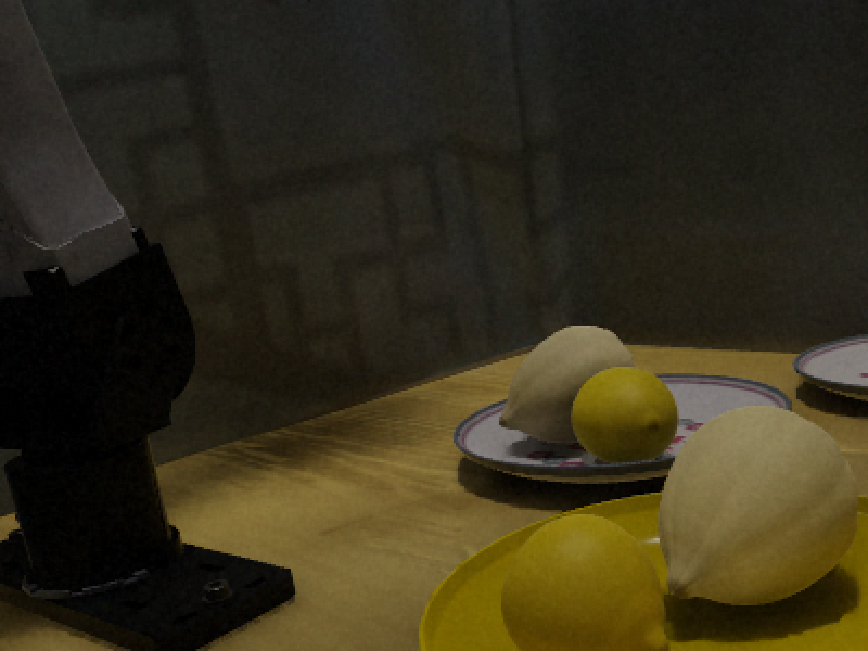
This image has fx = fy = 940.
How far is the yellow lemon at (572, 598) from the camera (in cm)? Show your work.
Actual span ≈ 5.1 cm
Endpoints: (503, 616), (659, 577)
Apparent span = √((659 − 503)² + (616 − 577)²) = 161 px
Depth = focal length × actual span / apparent span = 940 × 5.1 / 161 = 29.8 cm
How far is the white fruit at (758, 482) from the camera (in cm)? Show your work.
Actual span ≈ 6.9 cm
Endpoints: (758, 405), (758, 604)
Apparent span = 604 − 405 = 199 px
Depth = focal length × actual span / apparent span = 940 × 6.9 / 199 = 32.6 cm
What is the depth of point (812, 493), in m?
0.31
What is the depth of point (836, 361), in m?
0.66
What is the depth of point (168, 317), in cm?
43.0
